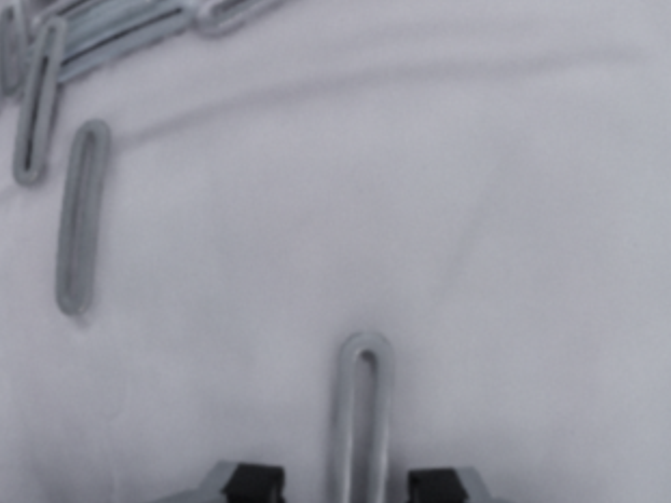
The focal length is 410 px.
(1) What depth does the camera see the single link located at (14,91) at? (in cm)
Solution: Roughly 10.9 cm from the viewpoint.
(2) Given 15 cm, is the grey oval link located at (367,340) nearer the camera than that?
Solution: yes
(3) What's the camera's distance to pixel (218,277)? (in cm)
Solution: I'd say 10.3 cm.
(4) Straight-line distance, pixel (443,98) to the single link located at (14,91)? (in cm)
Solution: Approximately 14.6 cm.
